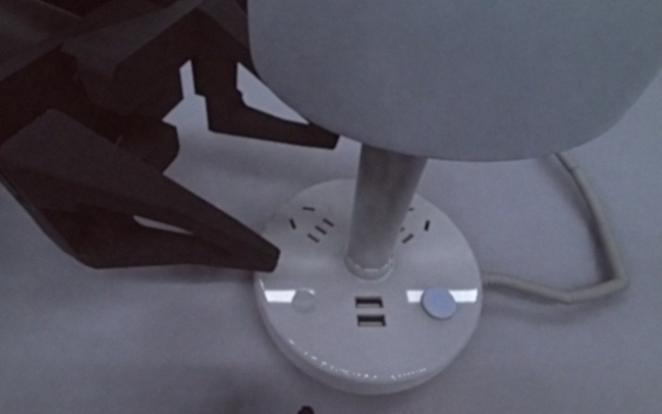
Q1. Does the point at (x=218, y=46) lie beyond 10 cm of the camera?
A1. yes

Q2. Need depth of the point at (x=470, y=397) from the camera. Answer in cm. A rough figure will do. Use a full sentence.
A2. Along the camera's viewing axis, the point at (x=470, y=397) is 17 cm out.

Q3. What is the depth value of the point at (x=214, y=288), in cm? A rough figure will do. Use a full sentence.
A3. The z-distance from the camera to the point at (x=214, y=288) is 19 cm.

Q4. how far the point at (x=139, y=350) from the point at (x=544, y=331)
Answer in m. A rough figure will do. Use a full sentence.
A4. Taking depth into account, the point at (x=139, y=350) and the point at (x=544, y=331) are 0.21 m apart.

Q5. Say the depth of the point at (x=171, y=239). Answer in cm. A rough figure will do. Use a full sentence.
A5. Relative to the camera, the point at (x=171, y=239) sits at a depth of 12 cm.

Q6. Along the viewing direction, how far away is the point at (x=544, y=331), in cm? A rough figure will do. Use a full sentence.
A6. From the viewpoint of this photo, the point at (x=544, y=331) is 19 cm away.

